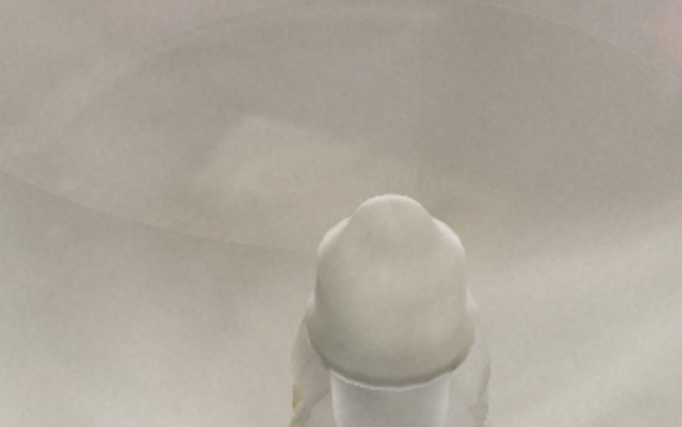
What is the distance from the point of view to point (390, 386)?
0.381ft

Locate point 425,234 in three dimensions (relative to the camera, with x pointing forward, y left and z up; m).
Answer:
(0.113, -0.005, -0.001)

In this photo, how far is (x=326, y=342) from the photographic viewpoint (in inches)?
4.60

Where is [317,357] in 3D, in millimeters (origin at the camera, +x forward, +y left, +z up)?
(118, 1, -9)

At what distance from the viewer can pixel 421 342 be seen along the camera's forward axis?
0.12 metres

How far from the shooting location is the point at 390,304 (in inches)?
4.45

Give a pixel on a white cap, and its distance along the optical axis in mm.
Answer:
[410, 278], 113 mm

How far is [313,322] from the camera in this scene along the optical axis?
0.388 ft

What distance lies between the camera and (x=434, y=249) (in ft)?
0.37

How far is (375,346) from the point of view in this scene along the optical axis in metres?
0.12

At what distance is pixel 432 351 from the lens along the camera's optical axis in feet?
0.38
